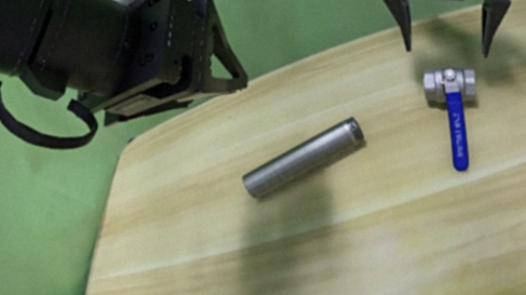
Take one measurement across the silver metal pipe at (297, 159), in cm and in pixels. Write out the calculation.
Actual size ≈ 14.8 cm
Edge pixels: (246, 187), (359, 127)
Size in the image = √((359 - 246)² + (187 - 127)²) = 128 px
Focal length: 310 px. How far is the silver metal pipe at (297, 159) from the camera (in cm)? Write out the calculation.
Distance from the camera = focal length × actual size / size in the image = 310 × 14.8 / 128 = 35.8 cm
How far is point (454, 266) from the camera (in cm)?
24.6
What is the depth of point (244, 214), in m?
0.376
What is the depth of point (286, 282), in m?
0.305
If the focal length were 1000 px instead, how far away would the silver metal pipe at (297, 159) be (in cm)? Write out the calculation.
Distance from the camera = focal length × actual size / size in the image = 1000 × 14.8 / 128 = 115.6 cm
